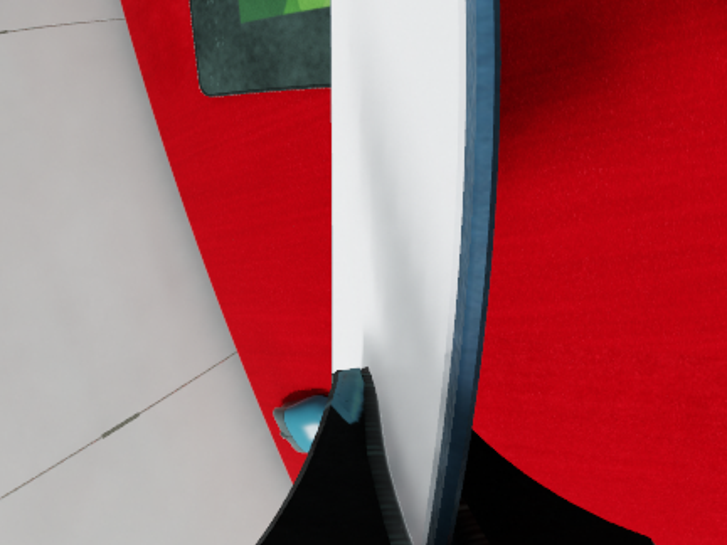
From the viewpoint, pixel 522,391 is farther than the blue notebook at pixel 386,128 by approximately 31.7 centimeters.
Looking through the camera, pixel 606,266 is about 32.4 centimeters away.
In this photo, of pixel 251,365 and pixel 596,74, the more distant one is pixel 251,365.
The estimated distance from the blue notebook at pixel 386,128 to pixel 697,411 is 35.9 centimeters.
Going straight from pixel 606,266 to pixel 133,41 covers 51.5 centimeters.
In this image, the depth of pixel 302,375 is roughly 53.8 centimeters.
Taking depth into account, pixel 302,375 and pixel 596,74 are 40.0 centimeters apart.
From pixel 522,391 to pixel 251,365 it is 31.6 centimeters.
